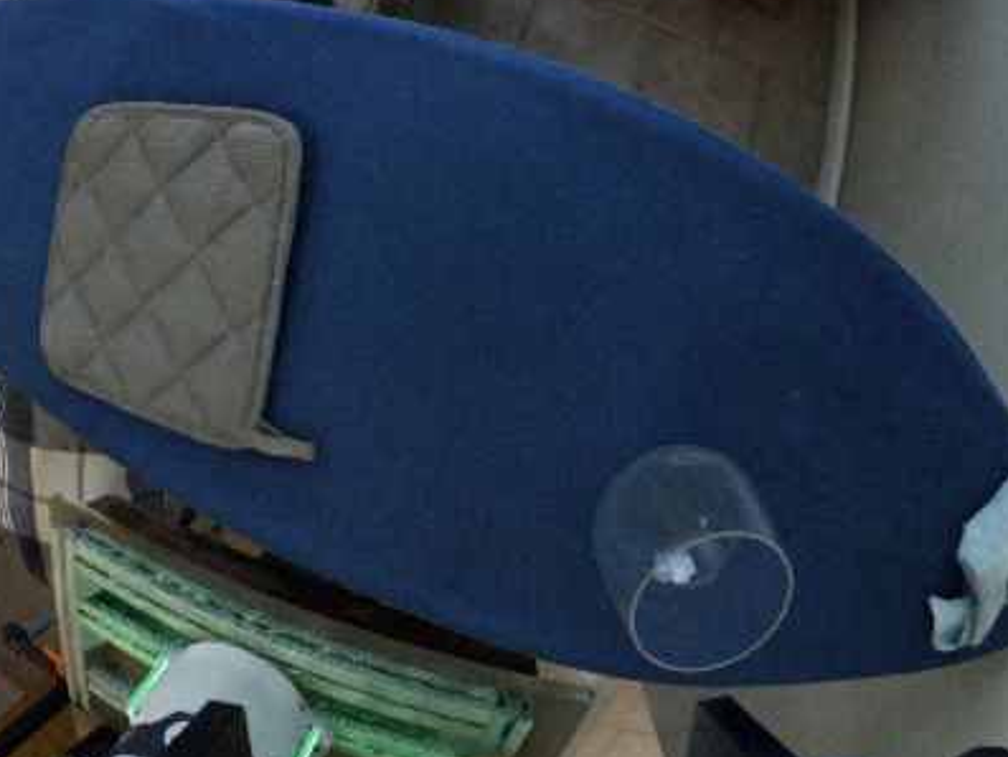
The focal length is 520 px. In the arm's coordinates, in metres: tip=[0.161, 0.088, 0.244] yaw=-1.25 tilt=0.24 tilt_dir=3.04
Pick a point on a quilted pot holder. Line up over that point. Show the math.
Quilted pot holder: at (204, 280)
Going straight down, the gripper lands at: (496, 464)
Error right in the image ~ -0.172 m
Error up in the image ~ 0.106 m
Image right, in the arm's axes = (cos(yaw), sin(yaw)) = (cos(-1.25), sin(-1.25)) = (0.315, -0.949)
Image up, in the arm's axes = (-sin(yaw), cos(yaw)) = (0.949, 0.315)
Move = error right * image right + error up * image up = -0.172 * (0.315, -0.949) + 0.106 * (0.949, 0.315) = (0.046, 0.197) m
Goal = tip + move = (0.161, 0.088) + (0.046, 0.197) = (0.207, 0.285) m
Length of the move = sqrt(0.046**2 + 0.197**2) = 0.202 m
Already lined up (within 0.02 m)? 0.202 >= 0.02, so no
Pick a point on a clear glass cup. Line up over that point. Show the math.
Clear glass cup: at (684, 501)
Going straight down, the gripper lands at: (496, 464)
Error right in the image ~ 0.080 m
Error up in the image ~ 0.009 m (as if seen from straight overhead; perspective puts the point's pixel below the landing spot)
Image right, in the arm's axes = (cos(yaw), sin(yaw)) = (cos(-1.25), sin(-1.25)) = (0.315, -0.949)
Image up, in the arm's axes = (-sin(yaw), cos(yaw)) = (0.949, 0.315)
Move = error right * image right + error up * image up = 0.080 * (0.315, -0.949) + 0.009 * (0.949, 0.315) = (0.034, -0.073) m
Goal = tip + move = (0.161, 0.088) + (0.034, -0.073) = (0.195, 0.015) m
Length of the move = sqrt(0.034**2 + (-0.073)**2) = 0.081 m
Already lined up (within 0.02 m)? 0.081 >= 0.02, so no
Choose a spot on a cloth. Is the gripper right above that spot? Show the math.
Cloth: at (1006, 567)
Going straight down, the gripper lands at: (496, 464)
Error right in the image ~ 0.374 m
Error up in the image ~ -0.078 m
Image right, in the arm's axes = (cos(yaw), sin(yaw)) = (cos(-1.25), sin(-1.25)) = (0.315, -0.949)
Image up, in the arm's axes = (-sin(yaw), cos(yaw)) = (0.949, 0.315)
Move = error right * image right + error up * image up = 0.374 * (0.315, -0.949) + (-0.078) * (0.949, 0.315) = (0.044, -0.379) m
Goal = tip + move = (0.161, 0.088) + (0.044, -0.379) = (0.205, -0.291) m
Length of the move = sqrt(0.044**2 + (-0.379)**2) = 0.382 m
Lined up (within 0.02 m)? 0.382 >= 0.02, so no
